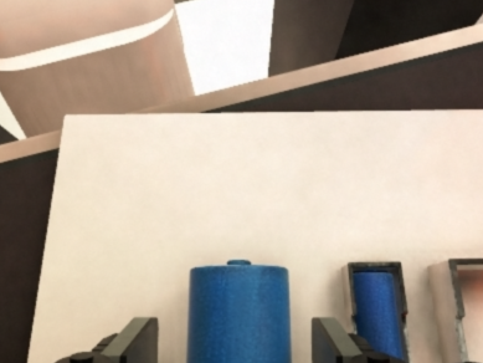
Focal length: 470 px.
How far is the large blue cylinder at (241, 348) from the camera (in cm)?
14.3
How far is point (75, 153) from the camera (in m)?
0.189
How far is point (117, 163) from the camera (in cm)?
18.8
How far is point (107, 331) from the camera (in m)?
0.164
